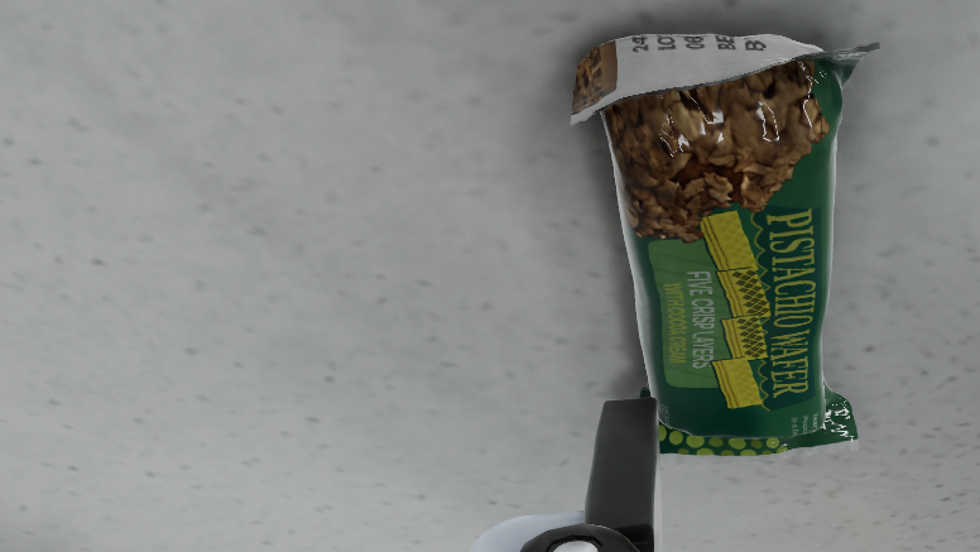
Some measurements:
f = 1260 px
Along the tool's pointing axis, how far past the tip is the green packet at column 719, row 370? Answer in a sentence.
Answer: The approach-axis offset between the TCP and the green packet at column 719, row 370 is 3.9in.
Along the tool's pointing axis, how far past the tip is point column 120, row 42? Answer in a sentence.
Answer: The approach-axis offset between the TCP and point column 120, row 42 is 2.8in.
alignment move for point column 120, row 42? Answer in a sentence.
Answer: Centering the claw on point column 120, row 42 means moving it 5.1in to the left and 1.8in up.
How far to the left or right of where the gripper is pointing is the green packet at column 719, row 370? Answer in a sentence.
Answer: Lining my fingers up with the green packet at column 719, row 370 takes a sideways move of 0.7in to the left.
